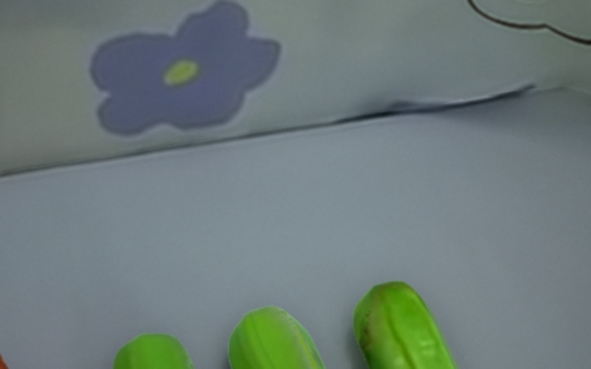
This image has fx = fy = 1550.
Operator: What is the depth value of the point at x=403, y=363?
Robot: ~828 mm
Operator: Depth of the point at x=386, y=337 from the viewer?
Robot: ~840 mm
Operator: distance camera the point at x=373, y=358
Robot: ~845 mm
Operator: I need the actual distance from the point at x=383, y=335 to the point at x=403, y=363, not the on-screen one.
Robot: ~21 mm
Operator: Depth to the point at x=383, y=335, please.
Robot: ~842 mm
Operator: How far into the scene is the point at x=174, y=355, counting from the camera?
Robot: ~816 mm
Operator: How far does the camera sit from the point at x=428, y=311?
Robot: ~855 mm
Operator: Tell me how far it is between the point at x=374, y=331 and the point at x=174, y=355.
Robot: ~112 mm
